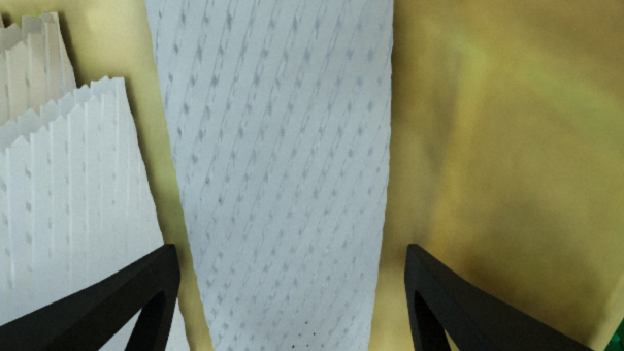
Is pixel (286, 149) in excess of 30cm from the lens? -> No.
Give the depth of pixel (364, 234) relative to the camera. Give it in cm. Number only. -> 14.2
depth from camera for pixel (83, 313)
Give it in cm. Number only. -> 9.3
how much farther is pixel (128, 331) compared to pixel (46, 113)
Give it in cm. Number only. -> 3.1
How far is pixel (46, 113) away from pixel (364, 234) (cm)? Number only. -> 9.0
Work out how far pixel (156, 125) is from the camera's viewpoint. Give it in cm. Number only. -> 12.7
Is distance camera to pixel (442, 259) smaller than 30cm? -> Yes.
